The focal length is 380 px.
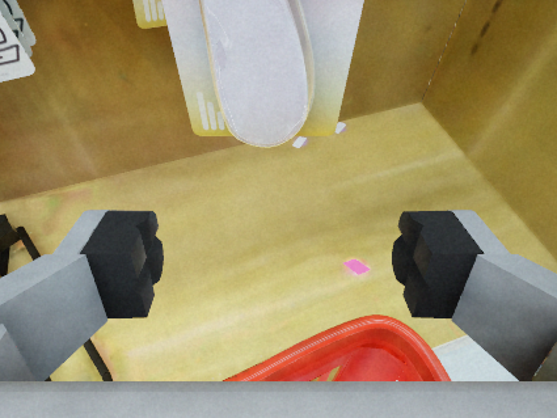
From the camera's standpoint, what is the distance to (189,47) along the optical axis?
0.494 feet

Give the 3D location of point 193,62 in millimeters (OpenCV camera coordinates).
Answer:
(-36, -62, 156)

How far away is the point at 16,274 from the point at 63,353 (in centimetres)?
1.8

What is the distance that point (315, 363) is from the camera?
202 millimetres

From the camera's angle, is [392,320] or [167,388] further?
[392,320]

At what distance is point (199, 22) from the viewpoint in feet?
0.465

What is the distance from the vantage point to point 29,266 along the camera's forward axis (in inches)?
2.53

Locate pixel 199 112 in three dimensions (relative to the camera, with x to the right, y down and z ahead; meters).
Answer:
(-0.038, -0.047, 0.180)

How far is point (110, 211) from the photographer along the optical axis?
80 millimetres

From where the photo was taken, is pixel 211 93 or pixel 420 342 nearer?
pixel 211 93

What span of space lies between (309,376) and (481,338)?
0.155 meters

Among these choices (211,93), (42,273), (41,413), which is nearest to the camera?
(41,413)

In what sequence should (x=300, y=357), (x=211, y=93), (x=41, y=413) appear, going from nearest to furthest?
(x=41, y=413), (x=211, y=93), (x=300, y=357)

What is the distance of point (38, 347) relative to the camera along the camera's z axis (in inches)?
2.53

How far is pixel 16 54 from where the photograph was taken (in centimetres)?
19.5

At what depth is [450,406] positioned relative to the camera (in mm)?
37

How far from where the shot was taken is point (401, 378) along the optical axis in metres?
0.215

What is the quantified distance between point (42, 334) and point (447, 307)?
0.077m

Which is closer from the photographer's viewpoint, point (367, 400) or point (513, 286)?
point (367, 400)

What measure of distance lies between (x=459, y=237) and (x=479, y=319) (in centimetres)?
1.6

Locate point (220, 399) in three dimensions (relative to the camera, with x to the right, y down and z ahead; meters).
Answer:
(-0.006, 0.019, 0.037)

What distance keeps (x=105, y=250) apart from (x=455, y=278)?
6.7 centimetres
